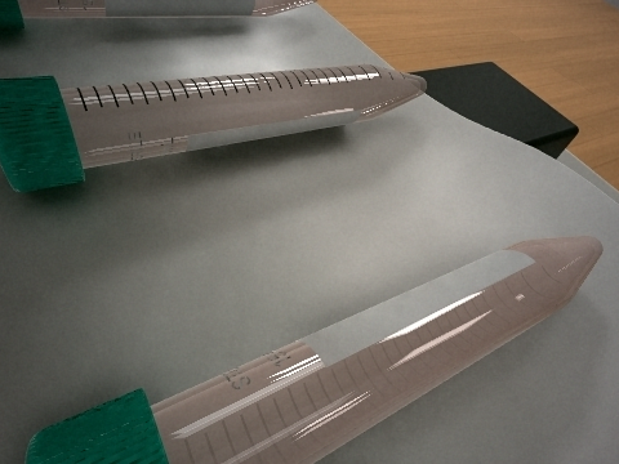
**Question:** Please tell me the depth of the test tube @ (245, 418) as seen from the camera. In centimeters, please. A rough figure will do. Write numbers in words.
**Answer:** five centimetres

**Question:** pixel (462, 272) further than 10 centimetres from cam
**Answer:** nope

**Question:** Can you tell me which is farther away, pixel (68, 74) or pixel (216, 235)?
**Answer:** pixel (68, 74)

